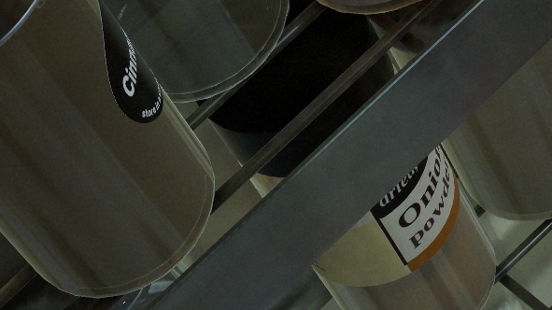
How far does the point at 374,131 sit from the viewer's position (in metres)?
0.378

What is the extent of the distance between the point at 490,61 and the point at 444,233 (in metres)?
0.097

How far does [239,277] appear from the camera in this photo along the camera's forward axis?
1.233ft

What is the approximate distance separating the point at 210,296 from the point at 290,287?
154 mm

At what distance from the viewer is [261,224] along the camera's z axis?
0.371m

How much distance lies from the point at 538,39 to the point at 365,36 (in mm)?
50

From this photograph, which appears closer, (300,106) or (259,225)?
(259,225)

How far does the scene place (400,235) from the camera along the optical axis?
0.466m

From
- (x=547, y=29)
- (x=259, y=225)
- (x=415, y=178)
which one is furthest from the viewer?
(x=415, y=178)

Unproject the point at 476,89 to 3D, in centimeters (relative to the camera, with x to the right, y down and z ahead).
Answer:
(4.1, -1.3, 39.1)

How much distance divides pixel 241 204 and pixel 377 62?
80 mm

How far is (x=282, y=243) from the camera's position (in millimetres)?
378

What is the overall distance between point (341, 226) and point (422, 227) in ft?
0.280

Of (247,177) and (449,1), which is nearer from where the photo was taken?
(247,177)

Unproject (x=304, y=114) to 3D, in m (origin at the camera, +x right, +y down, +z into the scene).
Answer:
(0.006, -0.008, 0.401)

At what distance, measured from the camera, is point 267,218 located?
37.2 cm

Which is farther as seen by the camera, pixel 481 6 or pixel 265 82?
pixel 265 82

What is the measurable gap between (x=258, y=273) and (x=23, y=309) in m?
0.067

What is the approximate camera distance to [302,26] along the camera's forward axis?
0.416 metres

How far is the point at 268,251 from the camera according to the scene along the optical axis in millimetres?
377

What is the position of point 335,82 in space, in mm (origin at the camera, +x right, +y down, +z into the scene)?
(12, -15, 402)

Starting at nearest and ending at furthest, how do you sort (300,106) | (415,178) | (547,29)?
(547,29) < (300,106) < (415,178)

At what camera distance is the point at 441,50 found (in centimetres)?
37.7
